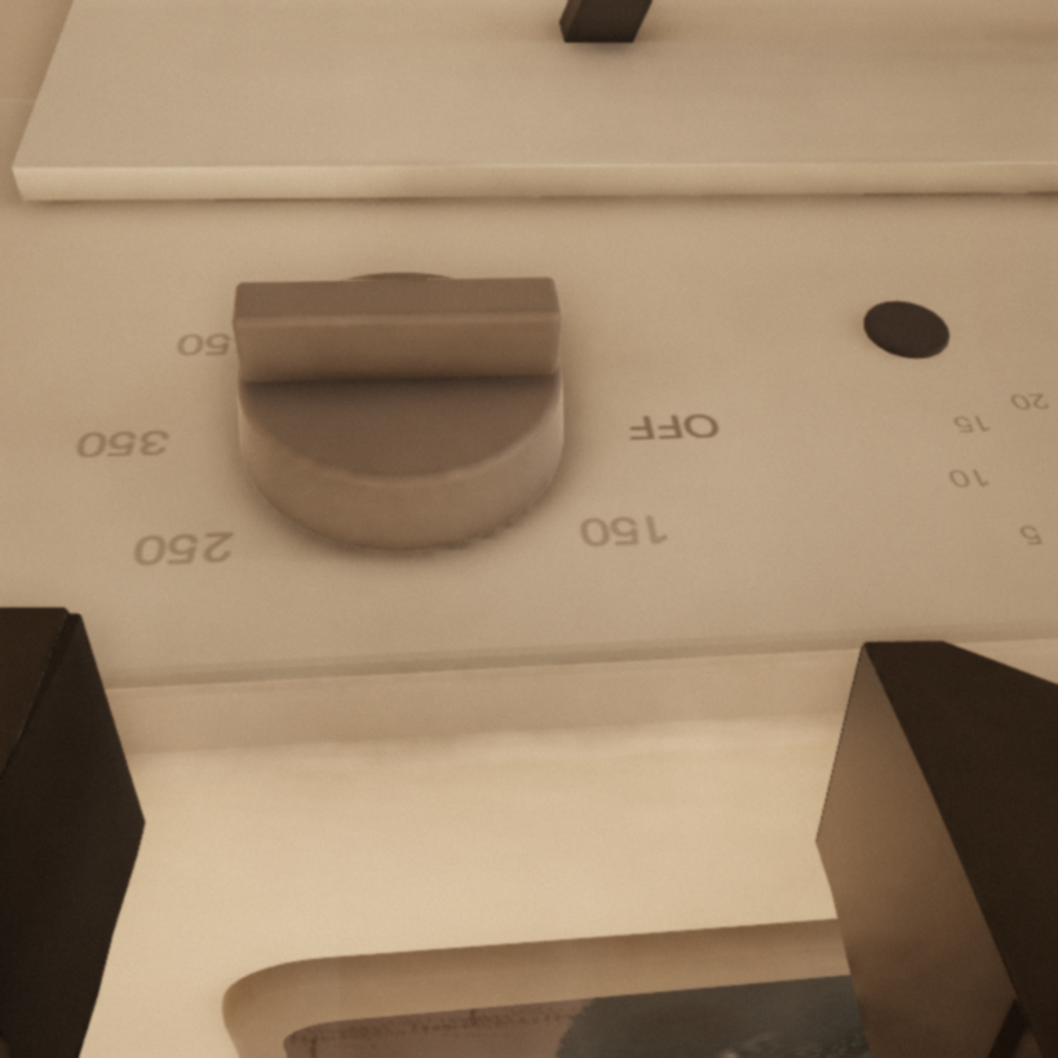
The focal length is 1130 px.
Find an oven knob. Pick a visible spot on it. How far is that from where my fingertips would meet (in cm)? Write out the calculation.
Where the fingertips would meet: at (492, 700), depth ≈ 8.5 cm
Oven knob: at (390, 451), depth ≈ 11.8 cm
Ahead = object depth − fingertip depth = 11.8 − 8.5 = 3.3 cm
Right of the fingertips ≈ -1.2 cm
Down from the fingertips ≈ -2.1 cm
Straight-line distance = √(ahead² + right² + down²) = √(3.3² + (-1.2)² + (-2.1)²) = 4.1 cm
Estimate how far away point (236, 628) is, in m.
0.115
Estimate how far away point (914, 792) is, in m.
0.067
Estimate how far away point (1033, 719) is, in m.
0.070
